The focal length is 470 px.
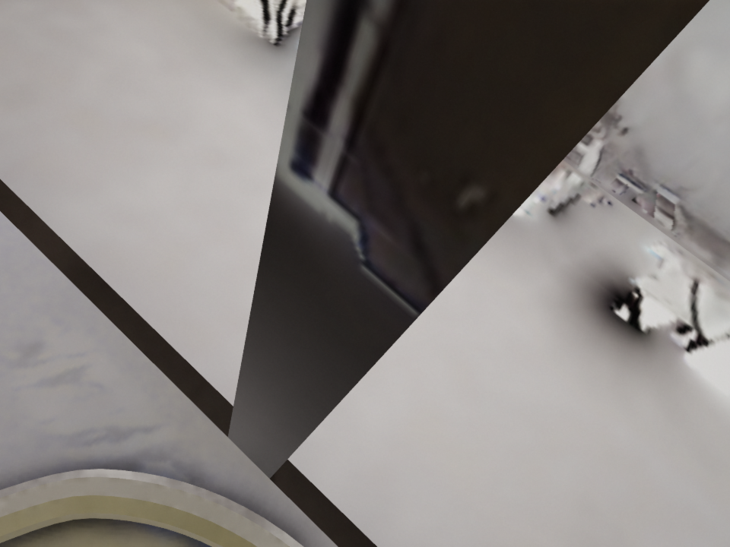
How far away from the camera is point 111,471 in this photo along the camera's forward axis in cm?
7.2

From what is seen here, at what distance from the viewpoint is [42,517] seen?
65 mm

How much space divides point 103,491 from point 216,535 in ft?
0.06

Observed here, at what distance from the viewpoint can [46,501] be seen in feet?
0.21

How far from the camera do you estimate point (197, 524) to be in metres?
0.07

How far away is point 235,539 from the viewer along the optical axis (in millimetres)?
71

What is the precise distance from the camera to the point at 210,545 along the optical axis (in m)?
0.07

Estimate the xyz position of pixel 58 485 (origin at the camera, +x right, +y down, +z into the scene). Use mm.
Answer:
(-46, 31, 67)

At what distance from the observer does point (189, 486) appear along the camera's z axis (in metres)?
0.07

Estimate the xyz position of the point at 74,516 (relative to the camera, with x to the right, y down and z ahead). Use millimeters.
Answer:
(-44, 37, 68)

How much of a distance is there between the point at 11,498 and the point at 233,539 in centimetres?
3.2

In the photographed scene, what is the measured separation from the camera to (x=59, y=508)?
6.6cm

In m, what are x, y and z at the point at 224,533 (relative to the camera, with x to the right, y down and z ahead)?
(-0.023, 0.040, 0.071)

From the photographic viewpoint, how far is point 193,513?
0.233 feet
